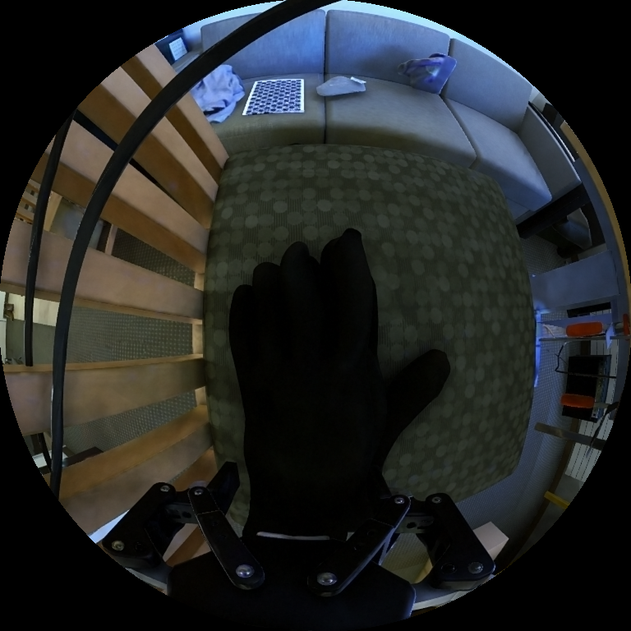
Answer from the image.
(1) Based on this photo, what's the distance between the chequered board located at (292, 100) and the black glove located at (313, 329)?
Solution: approximately 85.4 cm
(2) What's the straight distance from pixel (310, 421) over to pixel (112, 264)?
Solution: approximately 14.4 cm
(3) Please report the distance between the lens and pixel (203, 426).
Solution: approximately 16.5 cm
(4) How far into the scene is the black glove located at (313, 329), counting from the camera?
Solution: approximately 11.7 cm
